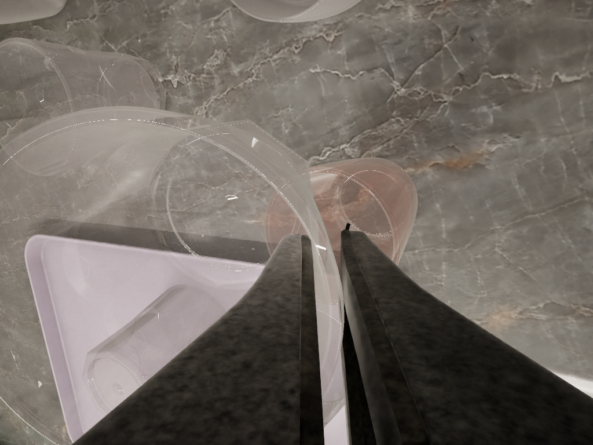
the surface at [437, 224] observed depth: 298 mm
the surface at [439, 61] to the surface at [437, 224] dist: 95 mm
estimated depth of the surface at [462, 174]: 282 mm
measured depth of the surface at [267, 307]: 68 mm
depth order the surface at [390, 4] vs the surface at [150, 44] - farther: the surface at [150, 44]
the surface at [324, 116] depth value: 310 mm
dist the surface at [390, 4] to the surface at [462, 174]: 104 mm
